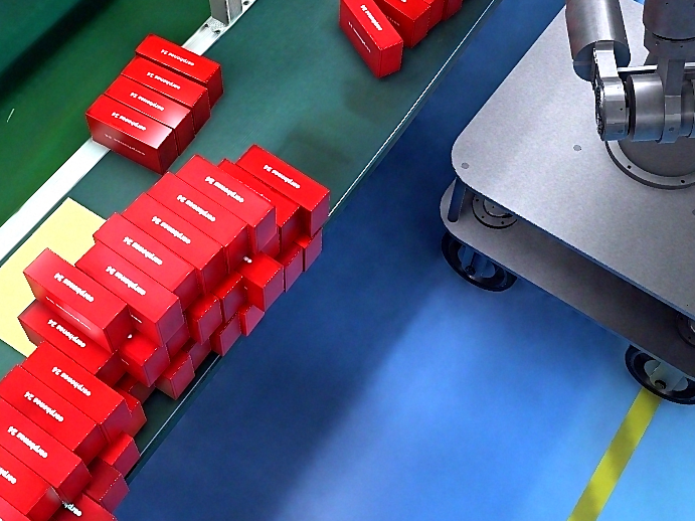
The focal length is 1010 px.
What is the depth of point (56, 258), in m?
1.145
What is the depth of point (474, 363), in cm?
196.1
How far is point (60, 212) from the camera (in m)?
1.400
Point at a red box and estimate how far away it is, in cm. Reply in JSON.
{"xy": [190, 66], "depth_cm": 145.4}
